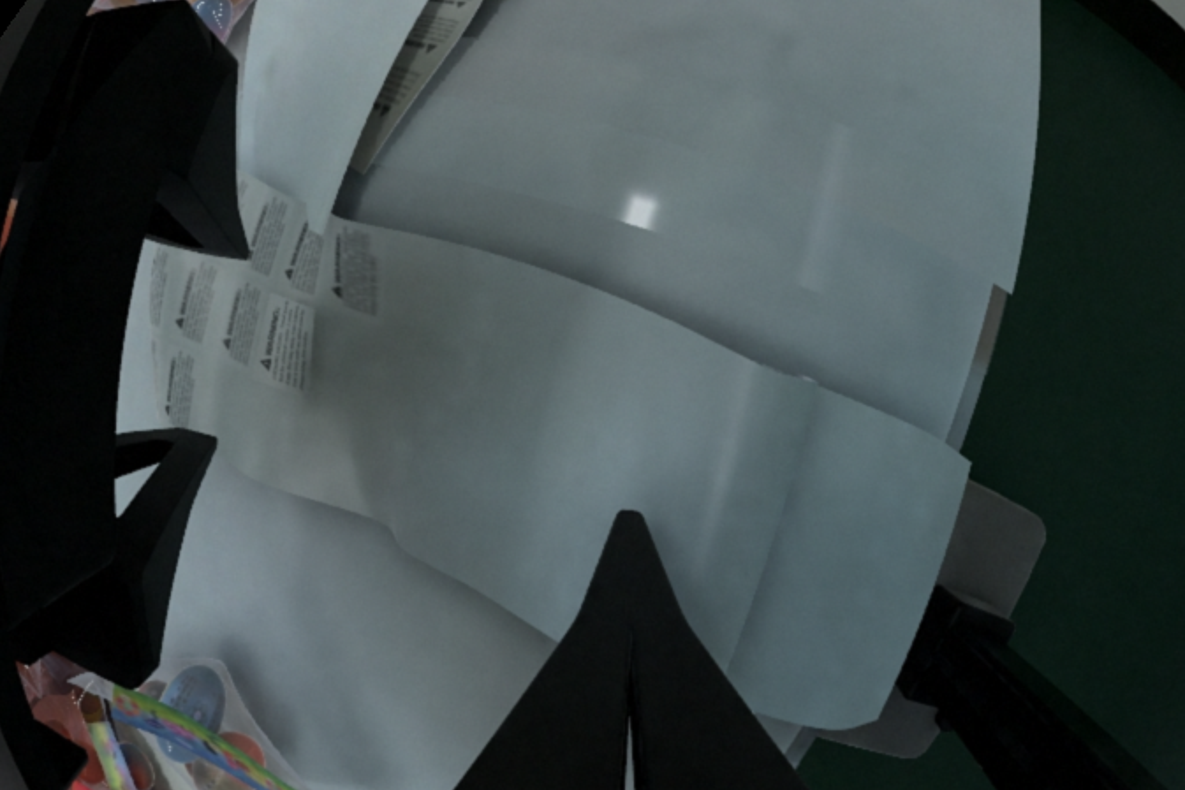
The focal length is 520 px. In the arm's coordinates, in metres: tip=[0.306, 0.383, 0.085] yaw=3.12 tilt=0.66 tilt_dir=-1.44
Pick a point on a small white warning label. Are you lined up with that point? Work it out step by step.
Small white warning label: at (286, 321)
Going straight down, the gripper lands at: (636, 513)
Gap right in the image ≈ -0.108 m
Gap up in the image ≈ 0.053 m
Image right, in the arm's axes = (cos(yaw), sin(yaw)) = (cos(3.12), sin(3.12)) = (-1.000, 0.022)
Image up, in the arm's axes = (-sin(yaw), cos(yaw)) = (-0.022, -1.000)
Move = gap right × image right + gap up × image up = -0.108 × (-1.000, 0.022) + 0.053 × (-0.022, -1.000) = (0.107, -0.055) m
Goal = tip + move = (0.306, 0.383) + (0.107, -0.055) = (0.413, 0.328) m
Distance to move = √(0.107² + (-0.055)²) = 0.120 m
Lined up (within 0.02 m)? 0.120 ≥ 0.02, so no
